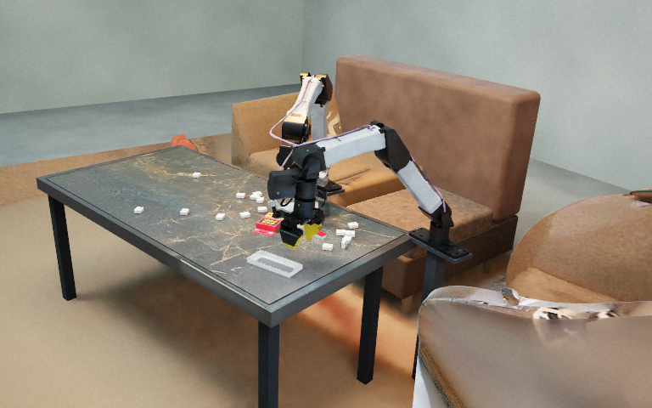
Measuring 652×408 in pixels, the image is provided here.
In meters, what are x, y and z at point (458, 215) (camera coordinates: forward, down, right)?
(2.430, 0.047, 0.548)

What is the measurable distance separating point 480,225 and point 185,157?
1277mm

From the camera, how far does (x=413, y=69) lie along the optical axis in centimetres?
282.5

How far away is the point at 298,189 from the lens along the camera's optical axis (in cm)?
154.1

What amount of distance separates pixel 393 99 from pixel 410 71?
155mm

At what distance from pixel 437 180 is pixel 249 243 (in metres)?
1.237

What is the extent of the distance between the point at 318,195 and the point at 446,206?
0.654 metres

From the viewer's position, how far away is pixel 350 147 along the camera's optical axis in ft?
5.069

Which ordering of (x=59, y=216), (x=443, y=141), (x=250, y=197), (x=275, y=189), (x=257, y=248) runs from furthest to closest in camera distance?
(x=443, y=141)
(x=59, y=216)
(x=250, y=197)
(x=257, y=248)
(x=275, y=189)

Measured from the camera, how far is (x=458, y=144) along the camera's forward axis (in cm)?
259.4

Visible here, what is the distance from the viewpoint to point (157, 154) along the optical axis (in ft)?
8.240

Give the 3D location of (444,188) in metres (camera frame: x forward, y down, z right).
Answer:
(2.713, -0.072, 0.545)

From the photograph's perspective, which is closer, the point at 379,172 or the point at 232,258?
the point at 232,258

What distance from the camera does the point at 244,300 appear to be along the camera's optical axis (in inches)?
59.18

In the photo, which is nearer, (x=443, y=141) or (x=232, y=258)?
(x=232, y=258)

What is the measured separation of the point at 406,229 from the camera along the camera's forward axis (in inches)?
89.88

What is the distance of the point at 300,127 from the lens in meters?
1.841
